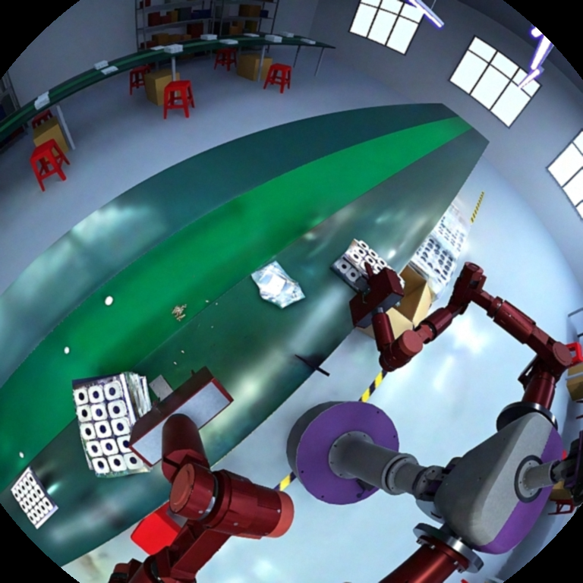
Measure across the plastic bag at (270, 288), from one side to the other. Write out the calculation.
Physical size ≈ 11.6 cm
Edge pixels: (259, 294), (291, 278)
Apparent size = √((291 - 259)² + (294 - 278)²) = 36 px
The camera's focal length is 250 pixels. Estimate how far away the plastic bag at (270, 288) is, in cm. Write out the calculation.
Distance from the camera = focal length × physical size / apparent size = 250 × 11.6 / 36 = 80.6 cm
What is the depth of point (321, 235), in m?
0.89
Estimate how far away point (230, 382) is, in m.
0.63
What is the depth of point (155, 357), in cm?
60.8
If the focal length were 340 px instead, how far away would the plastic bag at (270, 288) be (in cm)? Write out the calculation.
Distance from the camera = focal length × physical size / apparent size = 340 × 11.6 / 36 = 109.6 cm
